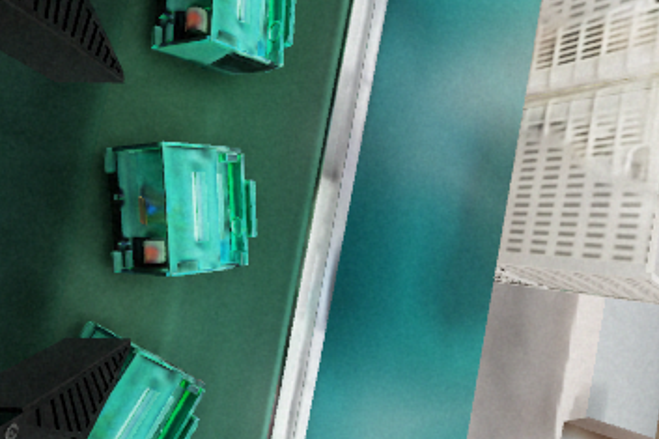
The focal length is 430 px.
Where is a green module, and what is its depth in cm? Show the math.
Position in the image: (157, 184)
Edges: (110, 209), (255, 209)
Size in the image = 255 − 110 = 145 px
Actual size ≈ 8.4 cm
Depth = focal length × actual size ÷ size in the image = 430 × 8.4 ÷ 145 = 24.9 cm
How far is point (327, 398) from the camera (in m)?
0.380
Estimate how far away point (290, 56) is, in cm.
33.0
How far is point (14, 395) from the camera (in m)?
0.122
